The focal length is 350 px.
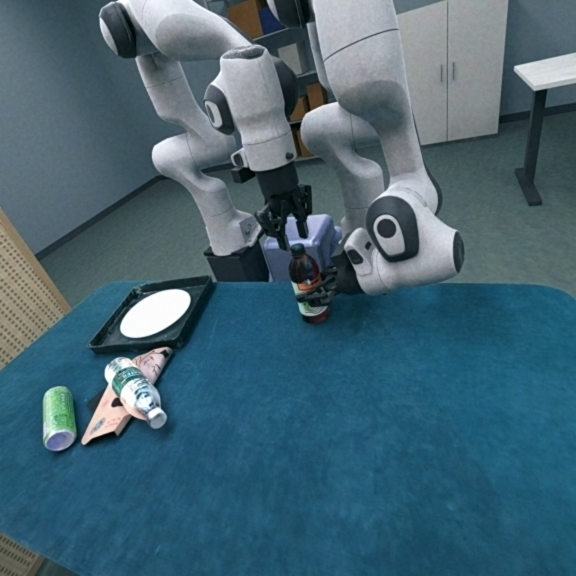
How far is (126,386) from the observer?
2.315 ft

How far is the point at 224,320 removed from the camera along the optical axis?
3.004 ft

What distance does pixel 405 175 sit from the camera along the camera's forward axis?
25.00 inches

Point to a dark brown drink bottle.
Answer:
[303, 270]

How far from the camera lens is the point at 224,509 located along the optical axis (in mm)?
531

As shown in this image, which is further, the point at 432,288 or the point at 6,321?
the point at 6,321

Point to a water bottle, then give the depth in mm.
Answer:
(136,389), 689 mm

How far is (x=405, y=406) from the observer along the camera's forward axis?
0.59m

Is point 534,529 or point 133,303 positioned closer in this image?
point 534,529

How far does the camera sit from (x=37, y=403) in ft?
2.75

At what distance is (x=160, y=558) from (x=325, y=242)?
88.2 centimetres

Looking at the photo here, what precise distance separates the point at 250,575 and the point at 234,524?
0.07 meters

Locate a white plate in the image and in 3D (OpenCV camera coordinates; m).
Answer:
(163,312), at (-0.361, 0.071, 1.016)

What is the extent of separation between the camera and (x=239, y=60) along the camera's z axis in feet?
1.70

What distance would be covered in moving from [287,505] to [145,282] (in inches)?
35.96

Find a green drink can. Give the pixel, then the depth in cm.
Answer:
[62,417], 70.8 cm

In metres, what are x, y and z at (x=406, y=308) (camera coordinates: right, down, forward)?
(0.264, 0.045, 0.781)

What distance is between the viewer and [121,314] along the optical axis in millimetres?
1047

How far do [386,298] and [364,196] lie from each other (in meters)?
0.27

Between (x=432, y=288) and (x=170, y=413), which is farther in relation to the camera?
(x=432, y=288)

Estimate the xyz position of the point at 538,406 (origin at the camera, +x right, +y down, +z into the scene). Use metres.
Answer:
(0.382, 0.181, 0.536)
